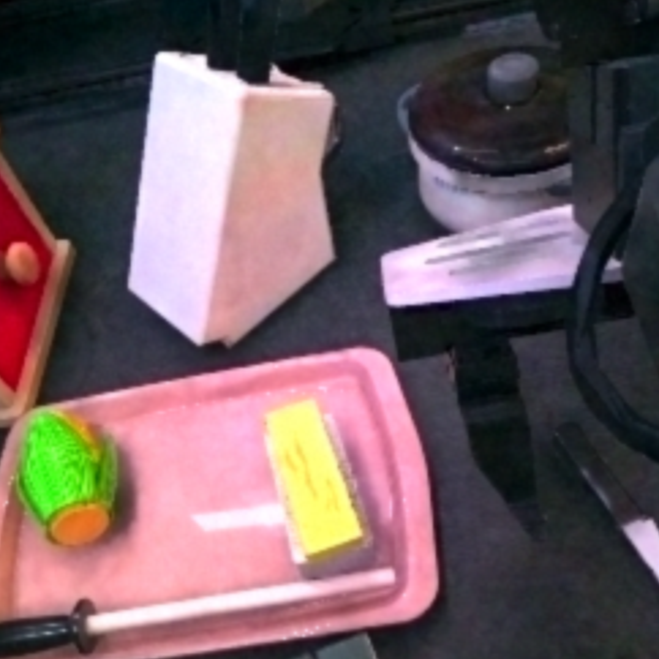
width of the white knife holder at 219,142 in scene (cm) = 11
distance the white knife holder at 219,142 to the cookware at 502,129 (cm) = 15
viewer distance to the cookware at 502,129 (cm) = 35
